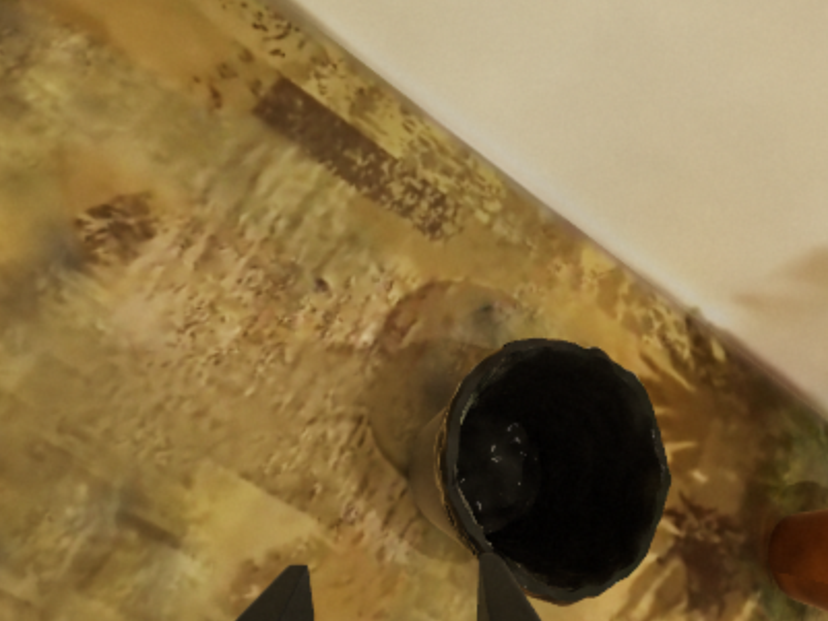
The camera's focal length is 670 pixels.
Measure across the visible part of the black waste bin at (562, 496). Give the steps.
Actual span ≈ 27.7 cm
Edges: (456, 389), (650, 542)
Apparent span = √((650 - 456)² + (542 - 389)²) = 247 px
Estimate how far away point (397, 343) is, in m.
0.936
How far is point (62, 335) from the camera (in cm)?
78.4
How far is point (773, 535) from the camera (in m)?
1.118
